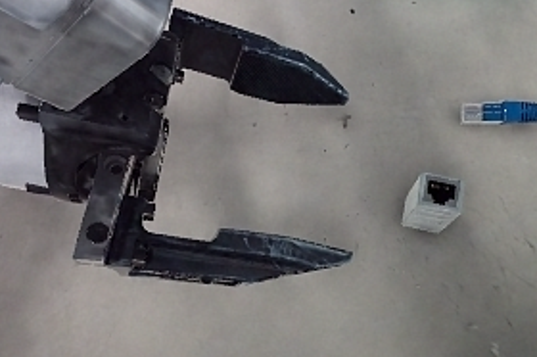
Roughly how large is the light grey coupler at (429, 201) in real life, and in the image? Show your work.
Real size ≈ 2.8 cm
Endpoints: (407, 197), (462, 208)
Apparent size = √((462 − 407)² + (208 − 197)²) = 56 px
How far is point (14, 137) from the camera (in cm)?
10.3
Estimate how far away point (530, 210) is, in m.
0.200
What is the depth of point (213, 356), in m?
0.184
